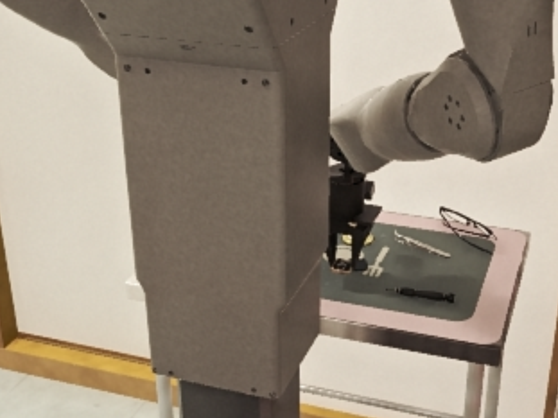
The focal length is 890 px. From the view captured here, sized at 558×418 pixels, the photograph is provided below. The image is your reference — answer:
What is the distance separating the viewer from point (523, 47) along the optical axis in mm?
803

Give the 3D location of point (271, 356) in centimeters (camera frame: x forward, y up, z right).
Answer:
(99.0, -16.4, -0.7)

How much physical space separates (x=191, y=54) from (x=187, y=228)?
0.196m

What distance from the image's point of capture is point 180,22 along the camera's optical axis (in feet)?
2.691

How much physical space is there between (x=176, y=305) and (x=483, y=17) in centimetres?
46.6

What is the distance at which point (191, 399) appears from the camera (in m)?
1.083

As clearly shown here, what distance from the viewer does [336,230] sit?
135.5cm

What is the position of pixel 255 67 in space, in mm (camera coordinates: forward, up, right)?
(850, 136, -22)

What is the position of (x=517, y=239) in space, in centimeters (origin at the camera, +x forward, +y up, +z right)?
(155.0, -5.4, 42.4)

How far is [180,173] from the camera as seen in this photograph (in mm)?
934

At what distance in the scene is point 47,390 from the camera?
2.167 meters

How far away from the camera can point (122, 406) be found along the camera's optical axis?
2.102 meters

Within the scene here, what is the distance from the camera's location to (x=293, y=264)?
95.9 centimetres

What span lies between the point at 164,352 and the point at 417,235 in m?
0.659

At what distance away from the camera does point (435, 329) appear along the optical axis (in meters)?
1.293
